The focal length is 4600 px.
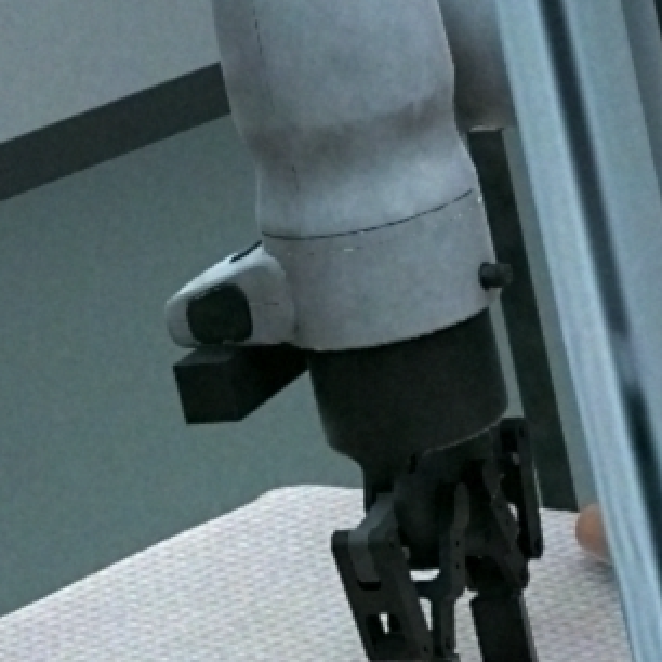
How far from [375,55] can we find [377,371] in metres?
0.126

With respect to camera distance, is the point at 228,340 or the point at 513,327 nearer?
the point at 228,340

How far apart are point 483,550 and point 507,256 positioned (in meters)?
0.963

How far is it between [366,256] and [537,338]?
1.070 m

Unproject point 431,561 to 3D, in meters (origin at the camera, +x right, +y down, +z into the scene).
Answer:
(0.040, 0.091, 1.816)

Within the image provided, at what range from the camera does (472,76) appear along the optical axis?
1.806m

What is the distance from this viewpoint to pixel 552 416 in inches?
111.80

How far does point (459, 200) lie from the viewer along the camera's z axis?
1.777 m

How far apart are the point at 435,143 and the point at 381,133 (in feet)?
0.089

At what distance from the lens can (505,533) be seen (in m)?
1.850

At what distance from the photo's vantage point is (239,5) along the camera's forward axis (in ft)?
5.751

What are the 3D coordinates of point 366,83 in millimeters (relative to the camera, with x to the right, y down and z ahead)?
(14, -94, 1747)

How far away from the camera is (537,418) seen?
2838 mm

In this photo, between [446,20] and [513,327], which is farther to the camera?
[513,327]

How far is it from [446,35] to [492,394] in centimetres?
14.2

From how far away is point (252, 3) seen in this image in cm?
174.8

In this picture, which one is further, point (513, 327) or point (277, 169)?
point (513, 327)

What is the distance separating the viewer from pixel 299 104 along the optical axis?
5.744 feet

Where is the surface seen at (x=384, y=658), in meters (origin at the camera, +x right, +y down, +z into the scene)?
(0.021, 0.128, 1.799)

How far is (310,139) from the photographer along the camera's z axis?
69.11 inches

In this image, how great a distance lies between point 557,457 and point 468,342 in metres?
1.059
